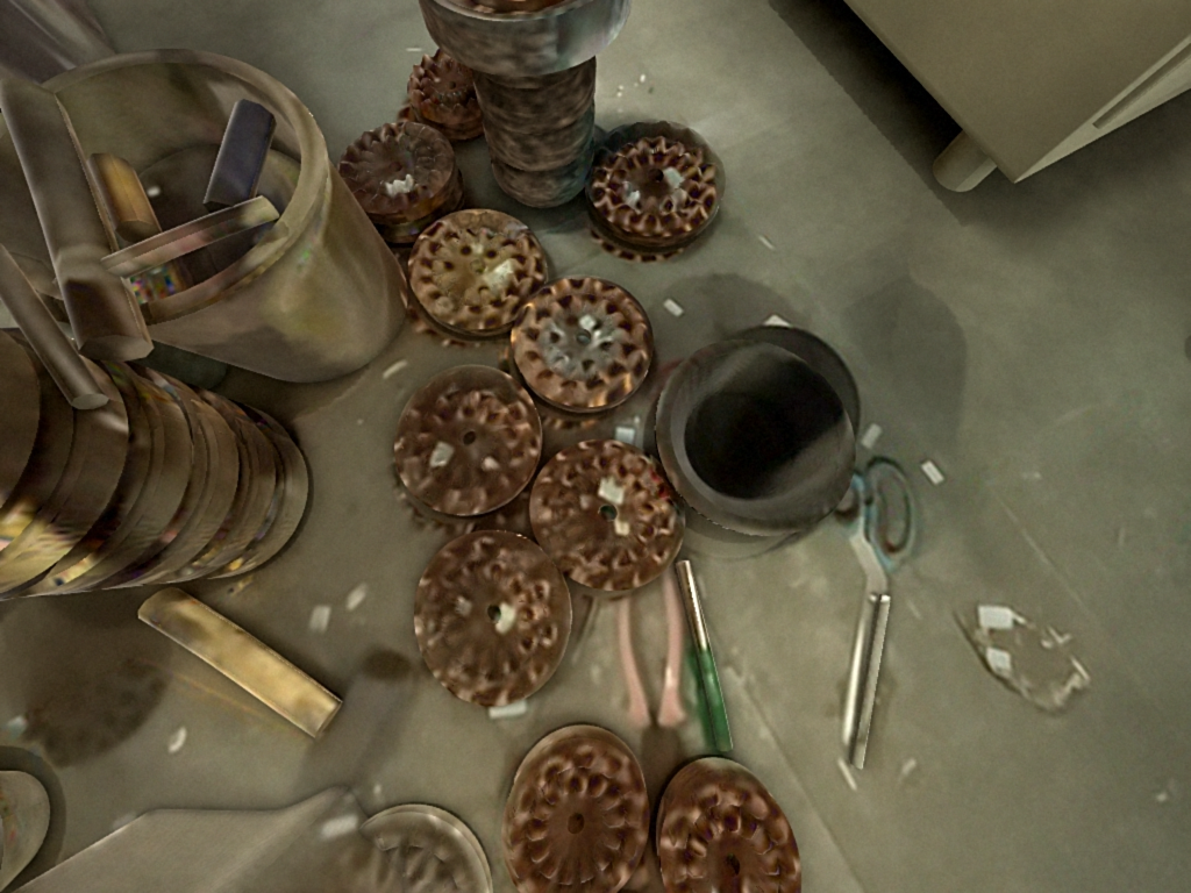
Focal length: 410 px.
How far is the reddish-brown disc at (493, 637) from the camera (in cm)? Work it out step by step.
Real size ≈ 12.7 cm
Edges: (493, 530), (493, 705)
Apparent size = 705 − 530 = 175 px
Depth = focal length × real size ÷ apparent size = 410 × 12.7 ÷ 175 = 29.8 cm
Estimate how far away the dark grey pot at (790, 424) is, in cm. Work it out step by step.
Real size ≈ 15.7 cm
Edges: (655, 437), (854, 437)
Apparent size = 854 − 655 = 199 px
Depth = focal length × real size ÷ apparent size = 410 × 15.7 ÷ 199 = 32.3 cm
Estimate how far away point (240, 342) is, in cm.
27.8
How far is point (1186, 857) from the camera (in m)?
0.308
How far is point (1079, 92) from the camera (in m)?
0.312
